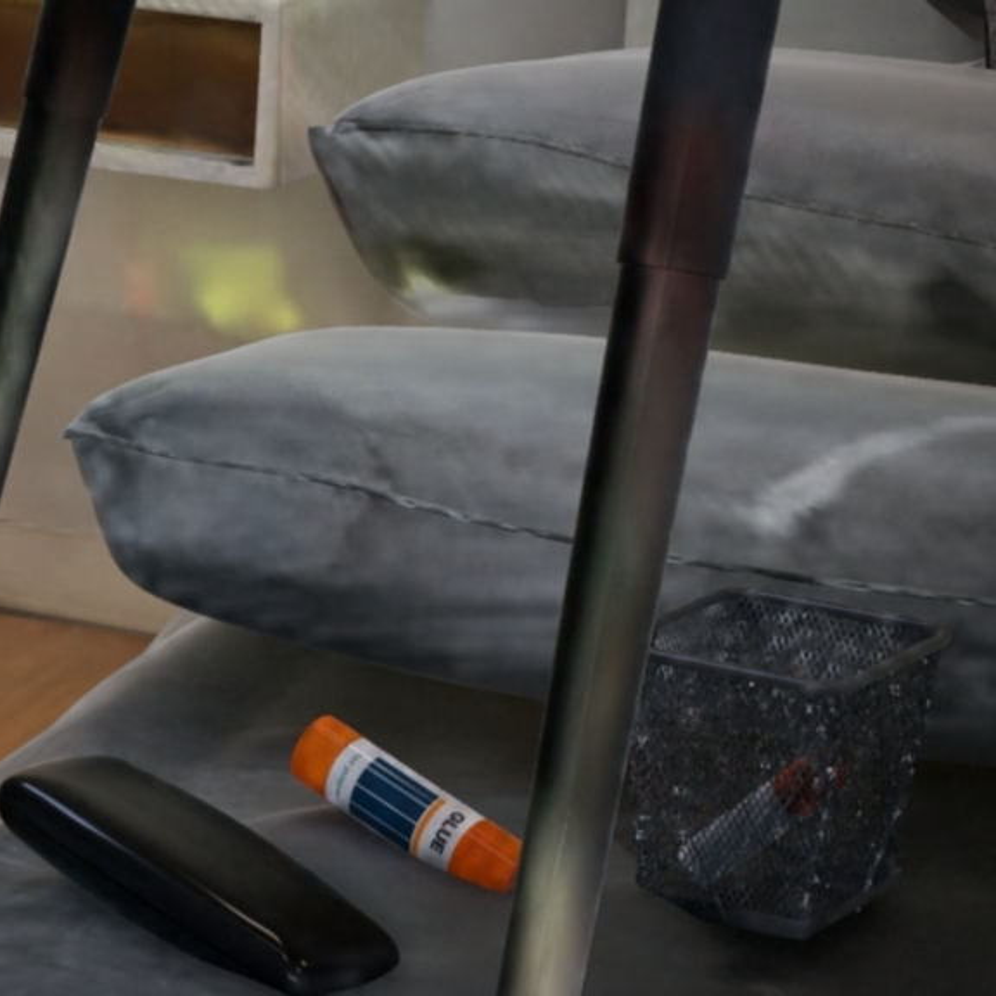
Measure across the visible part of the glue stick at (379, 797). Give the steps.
Physical span ≈ 2.7 cm
Edge pixels: (363, 822), (402, 763)
Span in pixels = √((402 − 363)² + (822 − 763)²) = 71 px
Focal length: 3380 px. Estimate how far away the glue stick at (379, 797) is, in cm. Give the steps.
Distance = focal length × physical span ÷ span in pixels = 3380 × 2.7 ÷ 71 = 128.5 cm
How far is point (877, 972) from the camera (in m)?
1.213
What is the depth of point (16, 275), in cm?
125.1
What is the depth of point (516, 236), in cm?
157.8
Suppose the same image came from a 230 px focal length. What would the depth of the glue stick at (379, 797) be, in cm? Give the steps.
Distance = focal length × physical span ÷ span in pixels = 230 × 2.7 ÷ 71 = 8.7 cm
